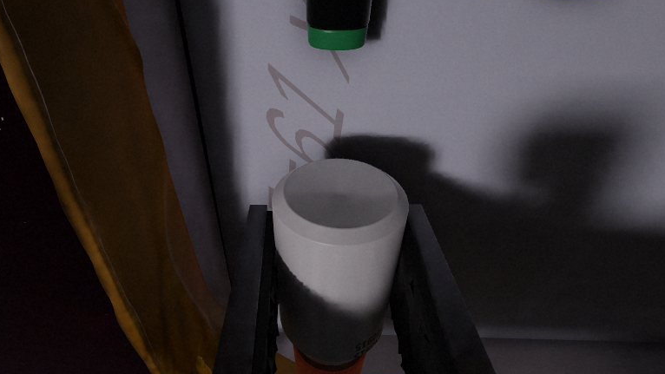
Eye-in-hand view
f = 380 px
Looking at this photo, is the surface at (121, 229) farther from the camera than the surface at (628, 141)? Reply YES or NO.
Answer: NO
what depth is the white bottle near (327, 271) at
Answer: about 7.2 centimeters
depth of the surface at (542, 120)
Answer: about 10.2 centimeters
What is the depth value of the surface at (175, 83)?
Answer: about 8.5 centimeters
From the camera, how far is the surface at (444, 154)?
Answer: about 10.7 centimeters
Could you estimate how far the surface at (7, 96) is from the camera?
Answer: about 9.2 centimeters
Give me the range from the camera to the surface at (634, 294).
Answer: about 14.5 centimeters
